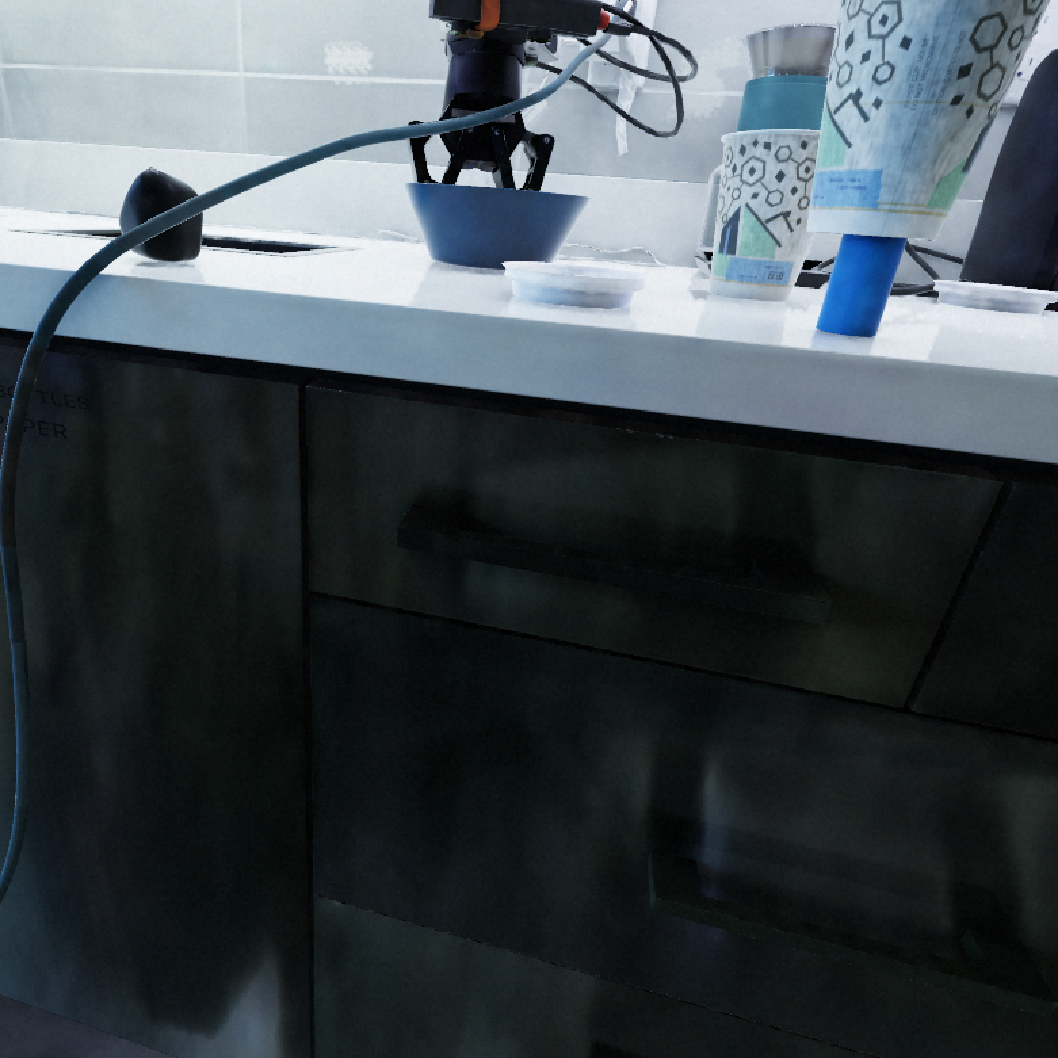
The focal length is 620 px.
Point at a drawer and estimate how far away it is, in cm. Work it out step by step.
Position in the image: (493, 493)
Edge pixels: (307, 502), (954, 589)
Size in pixels = √((954 - 307)² + (589 - 502)²) = 653 px
Real size ≈ 35.3 cm
Distance from the camera = focal length · real size / size in pixels = 620 · 35.3 / 653 = 33.5 cm
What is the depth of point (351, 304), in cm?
33.1
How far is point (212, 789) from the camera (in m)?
0.498
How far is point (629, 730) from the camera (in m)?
0.392
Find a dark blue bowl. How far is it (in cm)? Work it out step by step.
Position in the image: (491, 235)
Edge pixels: (417, 223), (570, 233)
Size in pixels = √((570 - 417)² + (233 - 223)²) = 153 px
Real size ≈ 14.0 cm
Distance from the camera = focal length · real size / size in pixels = 620 · 14.0 / 153 = 56.7 cm
